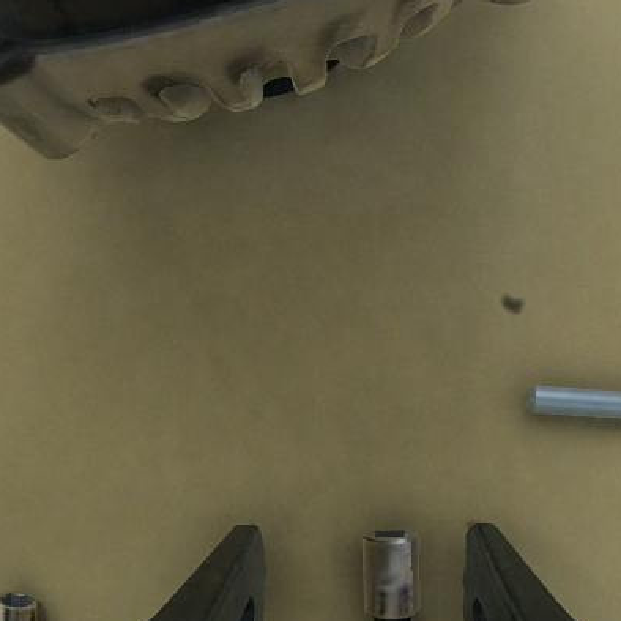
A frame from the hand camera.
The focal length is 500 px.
Tell me the distance from the viewpoint to the silver bit socket seen at column 394, row 554. Use cm. Leave out the unit. -> 9
For this photo, is pixel column 293, row 569 or pixel column 298, row 70 closer to the camera? -> pixel column 298, row 70
What is the distance between the camera and pixel column 415, row 438 in cm? Leave out the unit. -> 11
What's the depth of pixel column 615, row 133 in this frame in cm? Leave out the unit. -> 12
What's the depth of pixel column 213, row 145 in this frame in cm? Leave out the unit. -> 13
How far off is pixel column 478, row 331 from whoever took this picture in cm? Leave out the unit. -> 11
Say whether pixel column 445, row 171 is located less than 5.7 centimeters from the camera that shot this. -> no
